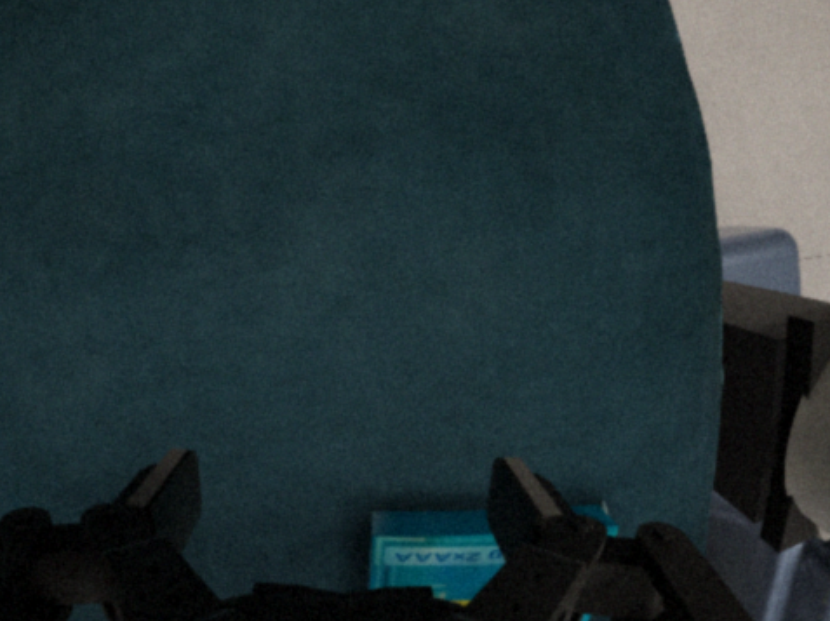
Tell me the gap between the fingertips and pixel 582,46.
a) 15.7 centimetres
b) 10.3 centimetres
c) 24.0 centimetres
d) 6.7 centimetres

c

What is the depth gap between the gripper fingertips and pixel 376,218, along the approach direction only?
a) 15.6 centimetres
b) 10.9 centimetres
c) 7.6 centimetres
d) 5.3 centimetres

b

Is pixel 35,133 sitting left or right of the fingertips?
a) left
b) right

a

Gripper needs to face pixel 376,218. What's the shift across and up/down?
a) right: 1.4 centimetres; down: 8.0 centimetres
b) right: 1.4 centimetres; up: 8.0 centimetres

b

How far must you still advance to be level with pixel 35,133?
a) 10.9 centimetres
b) 5.5 centimetres

a

